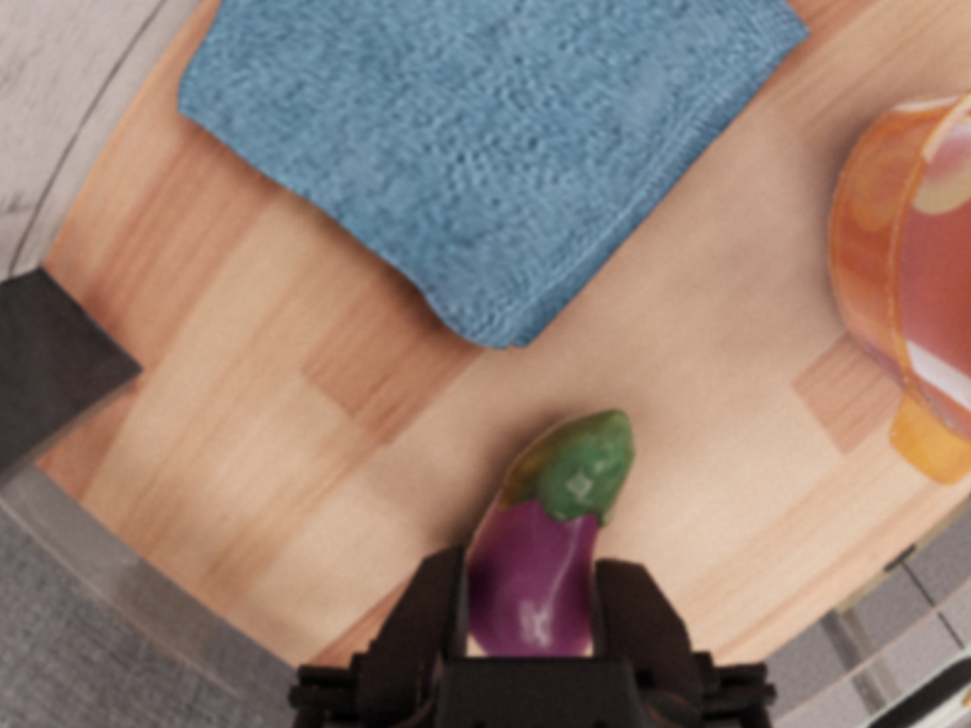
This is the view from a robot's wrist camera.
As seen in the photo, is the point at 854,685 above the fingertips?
No.
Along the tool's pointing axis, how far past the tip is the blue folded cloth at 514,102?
6 mm along the approach axis.
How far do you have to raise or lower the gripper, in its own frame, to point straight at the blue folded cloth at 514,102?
Go 113 mm up.
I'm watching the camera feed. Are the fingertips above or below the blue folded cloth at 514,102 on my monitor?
In the frame, the fingertips are below the blue folded cloth at 514,102.
